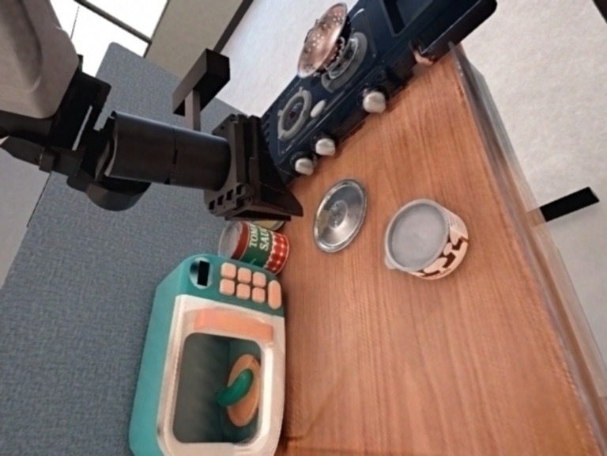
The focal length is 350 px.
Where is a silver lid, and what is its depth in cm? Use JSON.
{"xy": [344, 200], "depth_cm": 45.0}
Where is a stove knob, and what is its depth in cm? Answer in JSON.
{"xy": [373, 100], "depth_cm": 43.5}
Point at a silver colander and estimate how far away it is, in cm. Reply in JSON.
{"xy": [329, 60], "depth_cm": 42.4}
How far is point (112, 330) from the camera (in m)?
0.435
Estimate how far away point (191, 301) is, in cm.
39.8
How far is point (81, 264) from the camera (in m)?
0.444
